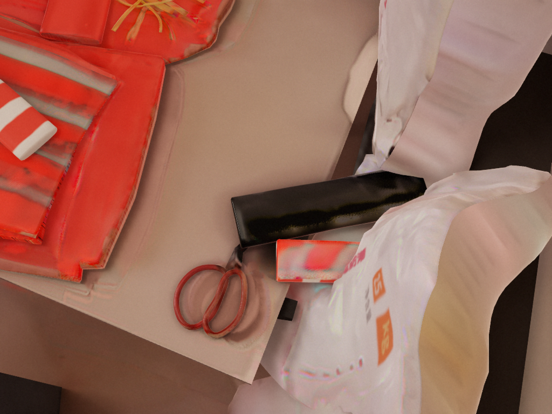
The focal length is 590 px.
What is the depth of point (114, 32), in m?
1.054
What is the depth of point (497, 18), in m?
0.749
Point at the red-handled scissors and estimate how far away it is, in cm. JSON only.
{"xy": [219, 293], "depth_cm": 90.2}
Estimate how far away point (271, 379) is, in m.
0.975
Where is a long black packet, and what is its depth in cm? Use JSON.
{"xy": [304, 216], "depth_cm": 94.3}
